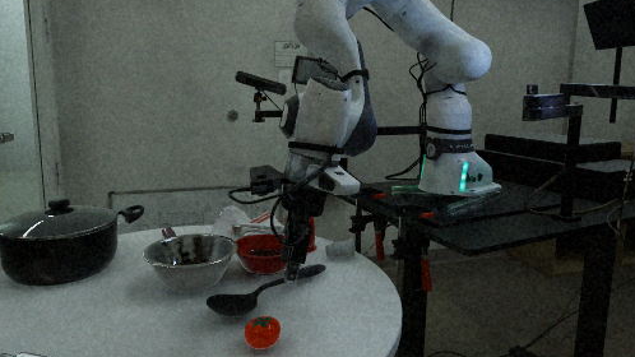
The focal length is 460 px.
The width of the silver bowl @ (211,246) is 16.2 centimeters.
